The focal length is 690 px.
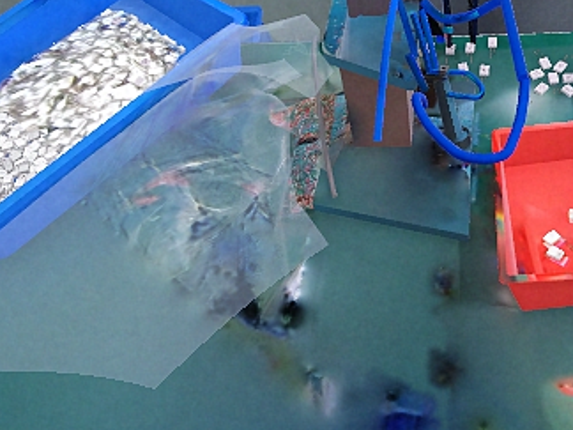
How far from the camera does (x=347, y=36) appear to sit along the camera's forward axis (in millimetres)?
685

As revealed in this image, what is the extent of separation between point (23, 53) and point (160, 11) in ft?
0.650

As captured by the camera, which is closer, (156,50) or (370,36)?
(370,36)

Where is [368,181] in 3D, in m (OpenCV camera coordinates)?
(0.093, -0.038, 0.776)

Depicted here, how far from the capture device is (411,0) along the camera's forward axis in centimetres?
69.6

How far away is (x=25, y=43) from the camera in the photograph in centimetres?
100.5

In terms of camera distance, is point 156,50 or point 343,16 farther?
point 156,50

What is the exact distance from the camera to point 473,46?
871 mm

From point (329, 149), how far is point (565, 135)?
0.263 meters

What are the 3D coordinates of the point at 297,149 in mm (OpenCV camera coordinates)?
(14, -78, 825)

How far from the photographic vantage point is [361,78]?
706 millimetres

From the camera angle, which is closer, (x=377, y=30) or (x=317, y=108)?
(x=377, y=30)

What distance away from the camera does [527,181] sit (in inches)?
29.44

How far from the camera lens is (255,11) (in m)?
1.449

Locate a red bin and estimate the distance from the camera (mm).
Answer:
(554, 181), 741 mm

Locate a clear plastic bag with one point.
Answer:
[214,216]

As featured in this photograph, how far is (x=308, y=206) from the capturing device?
0.785 meters

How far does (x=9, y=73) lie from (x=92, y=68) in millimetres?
149

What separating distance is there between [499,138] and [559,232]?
117 millimetres
